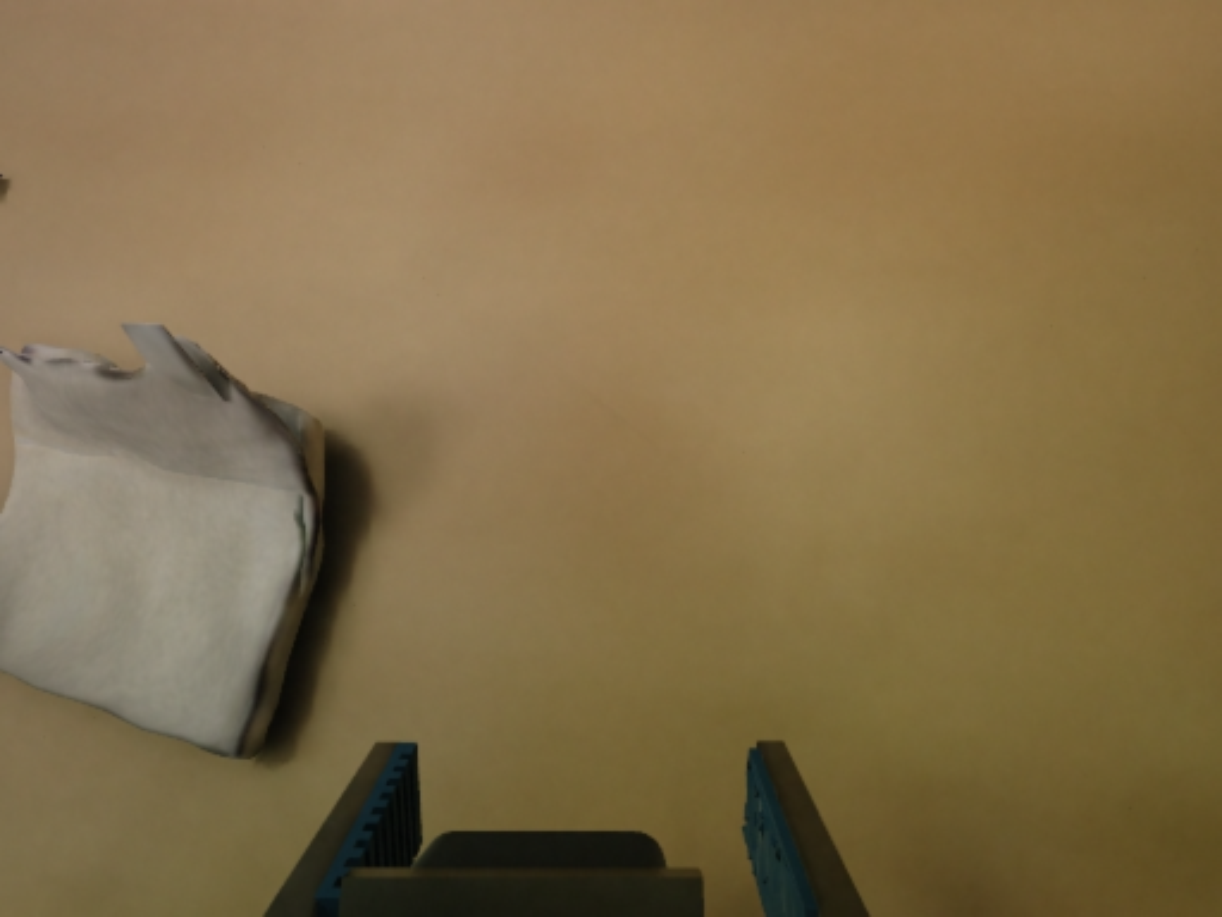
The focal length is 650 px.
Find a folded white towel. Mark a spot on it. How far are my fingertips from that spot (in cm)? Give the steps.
Where the fingertips would meet: at (580, 792), depth ≈ 14.1 cm
Folded white towel: at (196, 464), depth ≈ 25.9 cm
Forward = object depth - fingertip depth = 25.9 - 14.1 = 11.8 cm
Right of the fingertips ≈ -15.8 cm
Down from the fingertips ≈ -7.0 cm
Straight-line distance = √(forward² + right² + down²) = √(11.8² + (-15.8)² + (-7.0)²) = 20.9 cm
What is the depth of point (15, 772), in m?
0.276
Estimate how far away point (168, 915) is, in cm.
25.6
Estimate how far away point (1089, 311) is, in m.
0.244
